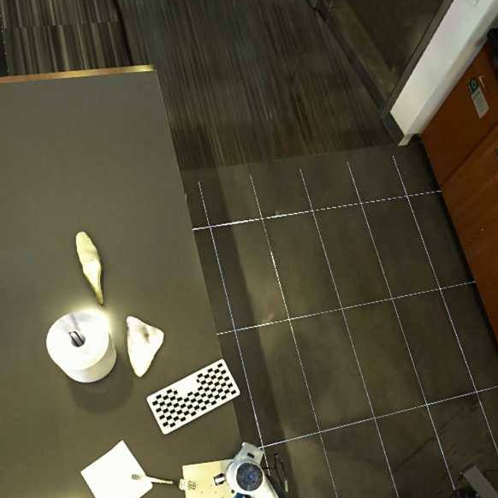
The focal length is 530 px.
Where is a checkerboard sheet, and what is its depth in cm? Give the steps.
Location: (186, 406)
Edge pixels: (154, 416), (231, 376)
Size in pixels = √((231 − 154)² + (416 − 376)²) = 87 px
Real size ≈ 27.4 cm
Distance = focal length × real size / size in pixels = 530 × 27.4 / 87 = 166.9 cm
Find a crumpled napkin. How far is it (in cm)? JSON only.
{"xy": [143, 350], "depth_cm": 172.8}
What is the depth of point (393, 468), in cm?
269.3
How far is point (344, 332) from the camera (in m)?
2.88
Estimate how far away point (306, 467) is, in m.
2.62
